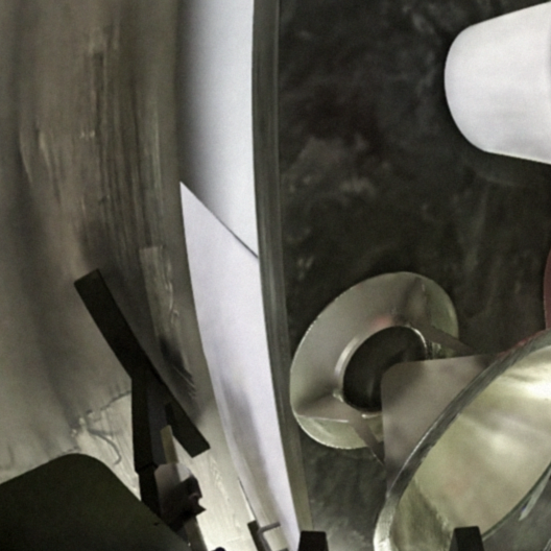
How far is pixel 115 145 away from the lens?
0.869 metres

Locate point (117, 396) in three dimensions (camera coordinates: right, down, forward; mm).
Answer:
(-471, 339, 1049)

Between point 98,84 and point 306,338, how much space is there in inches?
36.28

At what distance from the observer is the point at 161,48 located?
826 millimetres

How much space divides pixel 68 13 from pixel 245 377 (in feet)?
3.070

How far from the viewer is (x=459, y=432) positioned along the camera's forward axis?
6.14 inches

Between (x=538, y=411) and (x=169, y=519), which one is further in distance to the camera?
(x=169, y=519)

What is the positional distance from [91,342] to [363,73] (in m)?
1.036

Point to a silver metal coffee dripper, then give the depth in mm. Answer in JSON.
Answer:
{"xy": [444, 463], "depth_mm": 150}

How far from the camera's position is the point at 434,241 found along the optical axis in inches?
6.78

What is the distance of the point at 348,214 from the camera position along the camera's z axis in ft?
0.506

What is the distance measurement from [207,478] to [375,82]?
1365 millimetres

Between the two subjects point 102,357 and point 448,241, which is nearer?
point 448,241

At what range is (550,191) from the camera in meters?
0.191

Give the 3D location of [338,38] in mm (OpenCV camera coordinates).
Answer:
(20, -91, 130)

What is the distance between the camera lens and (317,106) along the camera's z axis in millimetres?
137

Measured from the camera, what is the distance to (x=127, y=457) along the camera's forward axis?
1.111 meters

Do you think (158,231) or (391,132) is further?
(158,231)
